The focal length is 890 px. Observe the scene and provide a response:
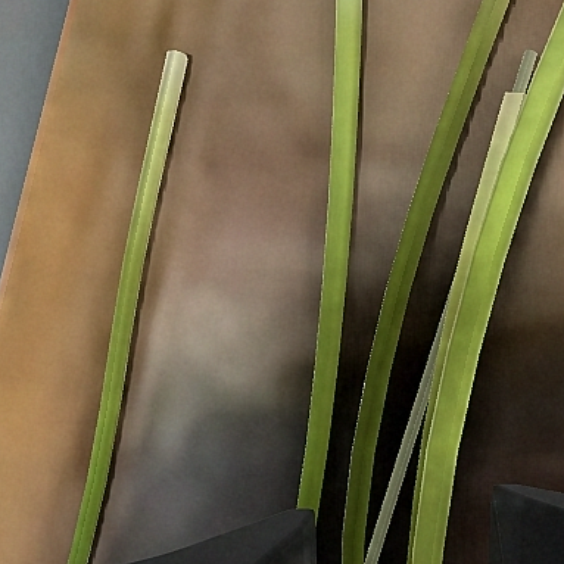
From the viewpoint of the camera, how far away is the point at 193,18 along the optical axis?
115mm

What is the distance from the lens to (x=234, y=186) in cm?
10.9

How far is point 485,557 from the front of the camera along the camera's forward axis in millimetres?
97

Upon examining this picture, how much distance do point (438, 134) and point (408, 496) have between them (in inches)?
1.65

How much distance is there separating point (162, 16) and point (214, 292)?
3.5cm

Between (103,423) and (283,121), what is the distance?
0.042m

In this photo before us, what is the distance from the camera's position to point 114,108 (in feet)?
0.370

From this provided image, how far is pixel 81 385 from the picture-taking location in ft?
0.346

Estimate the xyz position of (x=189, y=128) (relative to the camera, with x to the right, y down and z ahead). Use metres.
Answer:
(-0.011, -0.018, 0.111)

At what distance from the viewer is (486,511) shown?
0.321 ft

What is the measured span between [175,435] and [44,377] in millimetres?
17

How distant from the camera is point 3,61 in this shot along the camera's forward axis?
14.6 cm

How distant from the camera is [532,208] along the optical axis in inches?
4.14

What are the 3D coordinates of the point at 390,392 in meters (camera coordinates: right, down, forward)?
(0.013, 0.013, 0.102)

